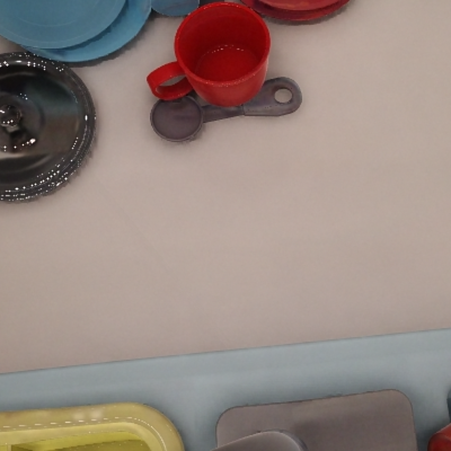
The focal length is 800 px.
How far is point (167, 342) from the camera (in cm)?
45.6
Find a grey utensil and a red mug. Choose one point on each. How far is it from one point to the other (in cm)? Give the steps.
Grey utensil: pixel (187, 113), depth ~ 49.4 cm
Red mug: pixel (232, 47), depth ~ 50.7 cm
Gap in the image plane ~ 5.1 cm
Depth gap = 50.7 - 49.4 = 1.3 cm
Straight-line distance = sqrt(gap in the image plane**2 + depth gap**2) = sqrt(5.1**2 + 1.3**2) = 5.3 cm
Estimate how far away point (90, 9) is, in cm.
50.7
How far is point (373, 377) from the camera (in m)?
0.358
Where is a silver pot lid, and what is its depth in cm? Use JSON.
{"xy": [24, 143], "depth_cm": 47.6}
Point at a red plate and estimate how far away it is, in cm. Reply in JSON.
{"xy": [330, 8], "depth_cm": 51.3}
